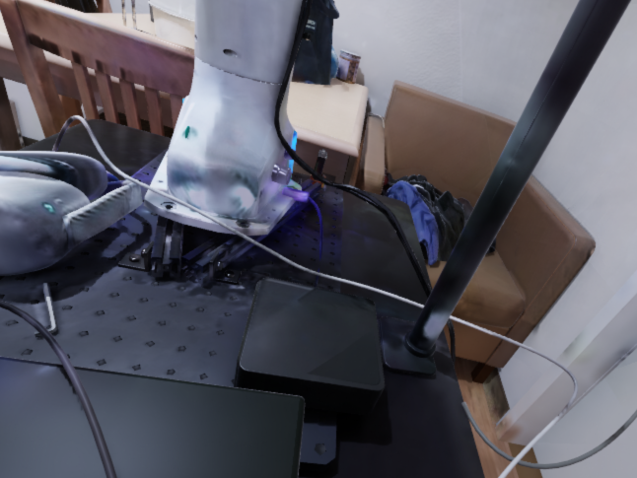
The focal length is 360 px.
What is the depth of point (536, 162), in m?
0.281
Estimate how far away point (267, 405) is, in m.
0.211
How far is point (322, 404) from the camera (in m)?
0.300
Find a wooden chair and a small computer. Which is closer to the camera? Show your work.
Wooden chair: pixel (37, 18), depth ≈ 62.8 cm
Small computer: pixel (292, 348), depth ≈ 29.9 cm
Compare the depths: 29.9 < 62.8
Closer: small computer
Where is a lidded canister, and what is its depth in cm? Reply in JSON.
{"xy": [349, 71], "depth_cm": 145.1}
